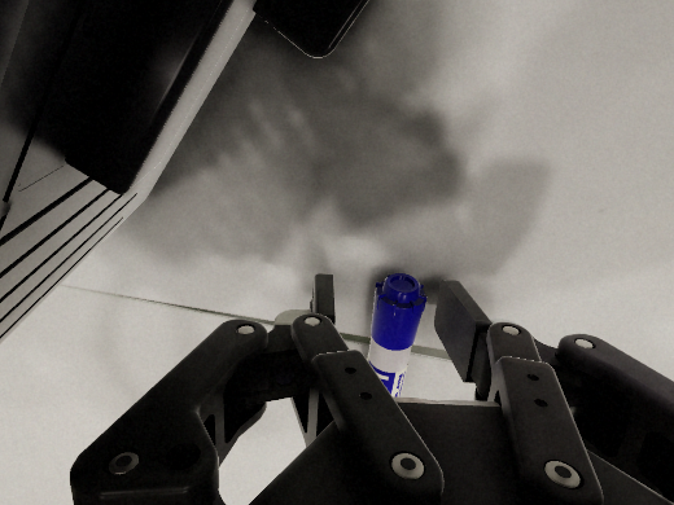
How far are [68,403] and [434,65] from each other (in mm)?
243

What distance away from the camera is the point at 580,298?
18.0cm

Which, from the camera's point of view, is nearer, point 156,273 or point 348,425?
point 348,425

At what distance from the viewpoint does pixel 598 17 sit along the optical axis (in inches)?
4.95

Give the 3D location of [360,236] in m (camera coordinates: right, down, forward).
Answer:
(0.009, -0.006, 0.165)

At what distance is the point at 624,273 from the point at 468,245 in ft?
0.211

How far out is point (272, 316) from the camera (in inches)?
7.34

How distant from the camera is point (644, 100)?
0.452 ft

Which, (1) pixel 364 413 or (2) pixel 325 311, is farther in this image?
(2) pixel 325 311

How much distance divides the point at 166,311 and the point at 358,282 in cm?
8.7

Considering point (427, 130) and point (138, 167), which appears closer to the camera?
point (138, 167)

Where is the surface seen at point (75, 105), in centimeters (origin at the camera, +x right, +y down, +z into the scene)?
(-3.0, -1.7, 4.8)

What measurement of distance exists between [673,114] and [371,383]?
0.439 feet

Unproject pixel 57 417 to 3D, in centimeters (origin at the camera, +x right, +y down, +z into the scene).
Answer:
(-15.6, 9.2, 23.1)

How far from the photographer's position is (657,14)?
0.411 feet

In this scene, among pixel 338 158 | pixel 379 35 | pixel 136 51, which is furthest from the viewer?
pixel 338 158

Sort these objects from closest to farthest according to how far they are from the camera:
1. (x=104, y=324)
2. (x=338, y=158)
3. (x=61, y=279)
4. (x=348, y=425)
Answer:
(x=348, y=425) < (x=61, y=279) < (x=338, y=158) < (x=104, y=324)

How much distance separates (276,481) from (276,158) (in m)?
0.105

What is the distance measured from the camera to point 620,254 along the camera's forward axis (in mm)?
168

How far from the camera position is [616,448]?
115 mm

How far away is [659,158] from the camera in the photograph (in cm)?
14.8

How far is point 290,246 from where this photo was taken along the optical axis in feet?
0.549

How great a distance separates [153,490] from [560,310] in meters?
0.170
